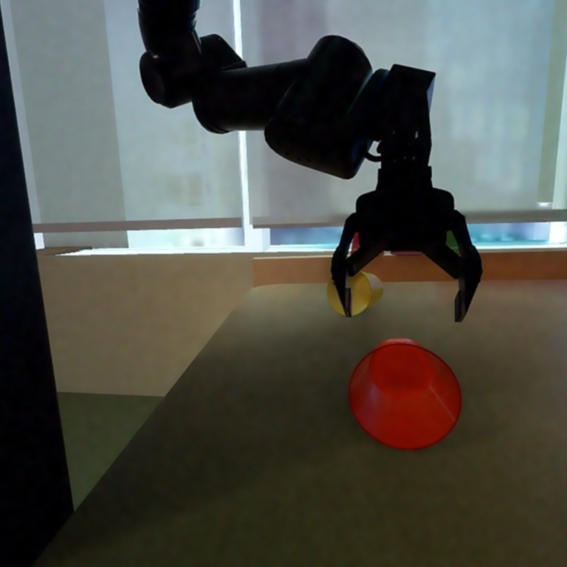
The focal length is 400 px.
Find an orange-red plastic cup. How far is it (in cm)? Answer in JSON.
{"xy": [399, 379], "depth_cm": 36.5}
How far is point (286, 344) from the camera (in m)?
0.517
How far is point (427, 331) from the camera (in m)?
0.551
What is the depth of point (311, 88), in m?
0.402
